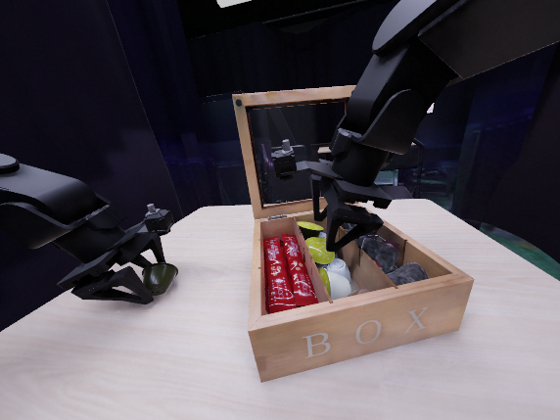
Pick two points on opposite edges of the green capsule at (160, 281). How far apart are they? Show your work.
Real span ≈ 5.1 cm
Edges: (160, 262), (160, 294)
Span in the image = 294 - 262 = 32 px
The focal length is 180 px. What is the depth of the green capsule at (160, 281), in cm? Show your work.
Distance from the camera = focal length · real span / span in the image = 180 · 5.1 / 32 = 28.7 cm
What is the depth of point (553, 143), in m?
0.90
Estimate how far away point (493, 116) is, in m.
1.07
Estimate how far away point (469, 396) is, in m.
0.16
